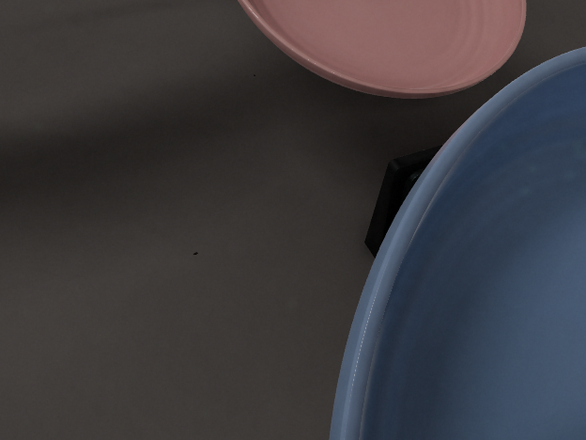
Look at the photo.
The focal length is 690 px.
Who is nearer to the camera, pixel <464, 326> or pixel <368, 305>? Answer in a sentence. Of the two, pixel <464, 326> and pixel <368, 305>, the one nearest the camera is pixel <368, 305>.
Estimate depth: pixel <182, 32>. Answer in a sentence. The camera sees pixel <182, 32> at a depth of 22.6 inches.
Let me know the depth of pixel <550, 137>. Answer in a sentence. In this image, the depth of pixel <550, 137> is roughly 6.5 inches.
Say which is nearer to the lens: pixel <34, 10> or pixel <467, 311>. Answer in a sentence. Between pixel <34, 10> and pixel <467, 311>, the one more in the foreground is pixel <467, 311>.
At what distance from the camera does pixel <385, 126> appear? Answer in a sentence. The depth at pixel <385, 126> is 20.6 inches.
